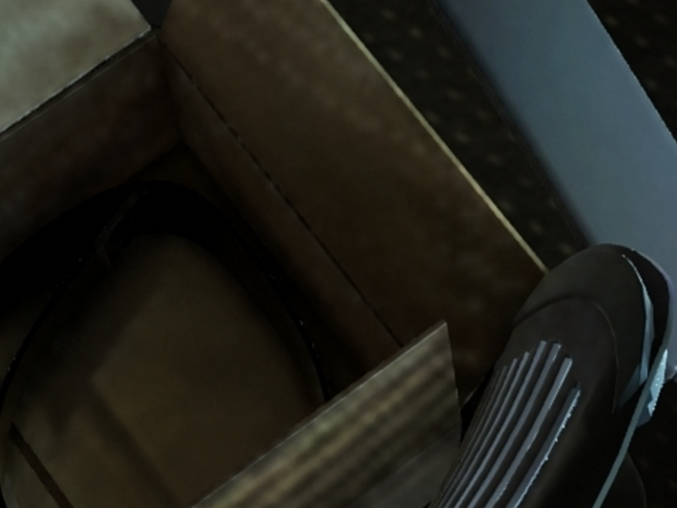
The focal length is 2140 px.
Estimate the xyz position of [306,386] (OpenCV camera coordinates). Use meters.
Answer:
(-0.015, 0.063, 1.014)

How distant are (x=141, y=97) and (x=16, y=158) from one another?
0.225ft

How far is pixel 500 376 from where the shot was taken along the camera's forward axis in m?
0.79

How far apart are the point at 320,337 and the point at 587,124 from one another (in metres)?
0.26

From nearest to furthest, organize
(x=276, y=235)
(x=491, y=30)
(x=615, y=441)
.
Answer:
(x=615, y=441)
(x=491, y=30)
(x=276, y=235)

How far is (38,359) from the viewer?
1.01m

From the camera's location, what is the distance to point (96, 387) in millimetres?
1017

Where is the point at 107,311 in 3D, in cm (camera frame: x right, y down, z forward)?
(-11.1, 2.8, 102.9)

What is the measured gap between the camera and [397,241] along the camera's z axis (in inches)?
33.91

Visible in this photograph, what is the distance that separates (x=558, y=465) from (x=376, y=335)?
1.084ft

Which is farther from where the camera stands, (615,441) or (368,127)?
(368,127)

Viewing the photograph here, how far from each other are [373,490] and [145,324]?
0.19 meters

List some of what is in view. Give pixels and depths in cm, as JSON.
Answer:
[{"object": "dark strap", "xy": [102, 225], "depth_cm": 102.5}]

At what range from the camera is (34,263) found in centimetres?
101.6

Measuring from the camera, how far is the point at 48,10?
0.94 m

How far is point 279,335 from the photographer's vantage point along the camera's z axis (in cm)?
102.0

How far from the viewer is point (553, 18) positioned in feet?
2.66

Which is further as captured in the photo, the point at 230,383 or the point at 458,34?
the point at 230,383
